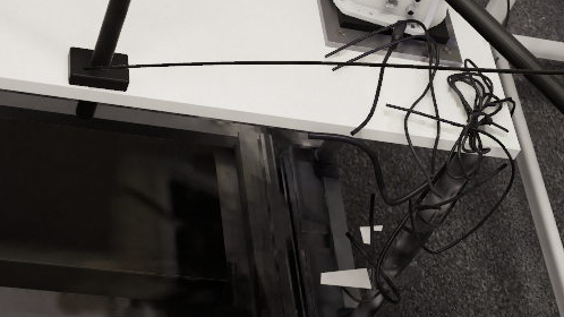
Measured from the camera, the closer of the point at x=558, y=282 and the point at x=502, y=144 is the point at x=502, y=144.
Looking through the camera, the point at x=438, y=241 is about 3.1 m away.
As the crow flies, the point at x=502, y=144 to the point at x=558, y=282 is 0.8 m.
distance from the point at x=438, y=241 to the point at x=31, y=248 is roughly 1.0 m
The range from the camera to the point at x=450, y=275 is 3.1 m.
